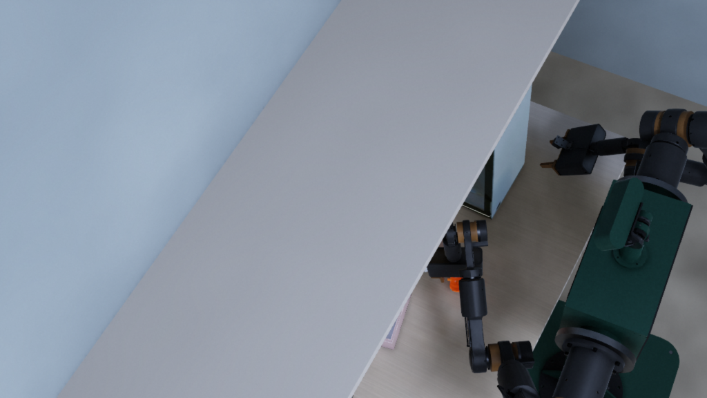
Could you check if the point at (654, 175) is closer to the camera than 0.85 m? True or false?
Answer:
false
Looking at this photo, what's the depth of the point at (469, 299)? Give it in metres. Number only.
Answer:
2.01
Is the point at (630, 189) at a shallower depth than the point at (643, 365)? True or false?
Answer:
true
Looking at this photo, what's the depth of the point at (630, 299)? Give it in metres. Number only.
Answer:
1.72
